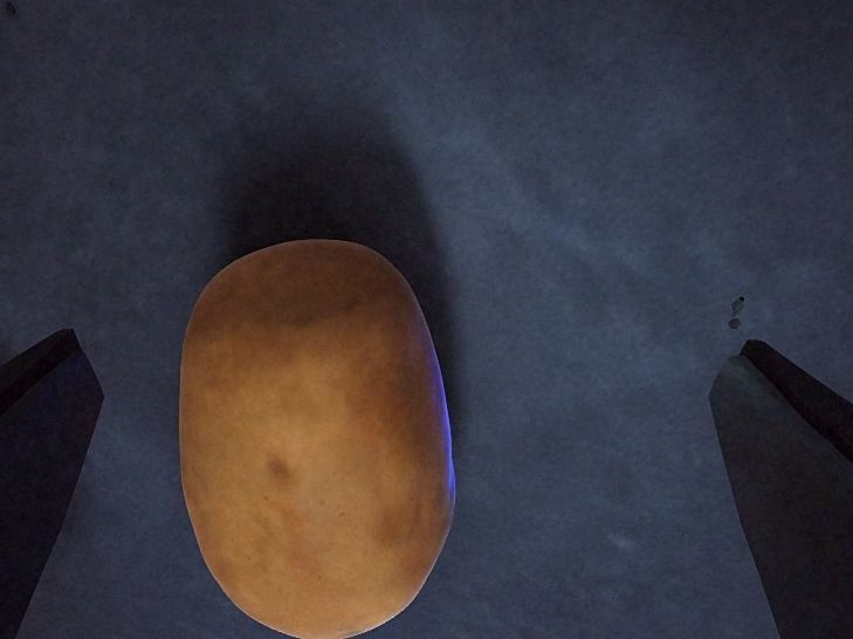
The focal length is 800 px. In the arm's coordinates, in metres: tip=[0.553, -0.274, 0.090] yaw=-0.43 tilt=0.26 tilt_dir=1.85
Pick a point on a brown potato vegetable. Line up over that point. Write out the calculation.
Brown potato vegetable: pixel (281, 487)
Going straight down, the gripper lands at: (486, 190)
Gap right in the picture ≈ -0.030 m
Gap up in the picture ≈ -0.040 m
Picture right, in the arm's axes = (cos(yaw), sin(yaw)) = (cos(-0.43), sin(-0.43)) = (0.909, -0.417)
Picture up, in the arm's axes = (-sin(yaw), cos(yaw)) = (0.417, 0.909)
Move = gap right × picture right + gap up × picture up = -0.030 × (0.909, -0.417) + (-0.040) × (0.417, 0.909) = (-0.044, -0.024) m
New position = tip + move = (0.553, -0.274) + (-0.044, -0.024) = (0.509, -0.298) m
Distance to move = √((-0.044)² + (-0.024)²) = 0.050 m
Already lined up (within 0.02 m)? 0.050 ≥ 0.02, so no
